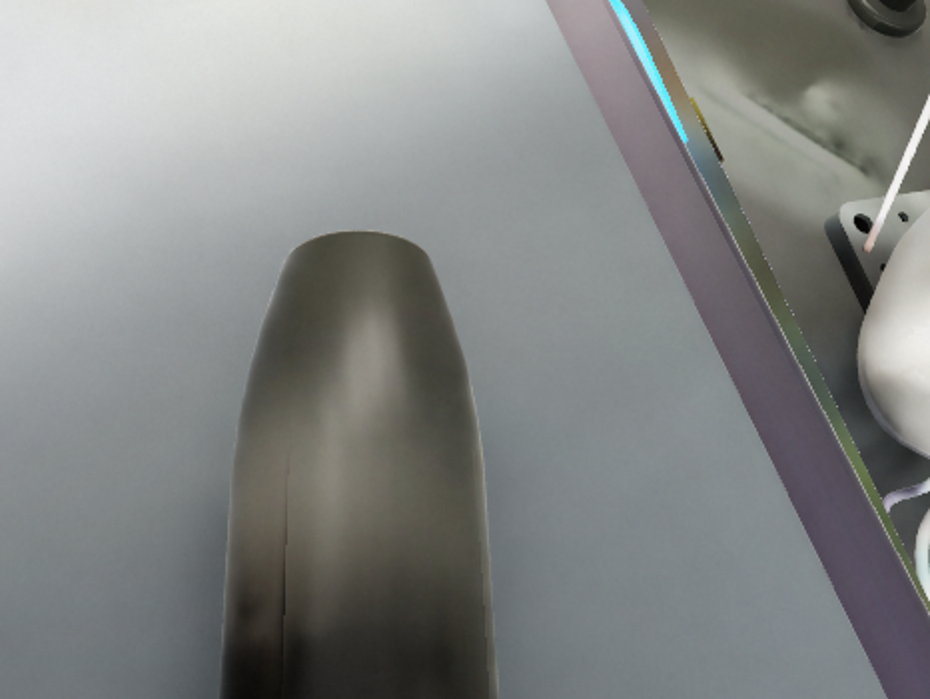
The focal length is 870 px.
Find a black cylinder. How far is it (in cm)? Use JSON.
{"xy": [336, 626], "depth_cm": 10.9}
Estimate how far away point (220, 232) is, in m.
0.20
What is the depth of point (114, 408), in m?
0.18
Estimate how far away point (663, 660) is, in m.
0.18
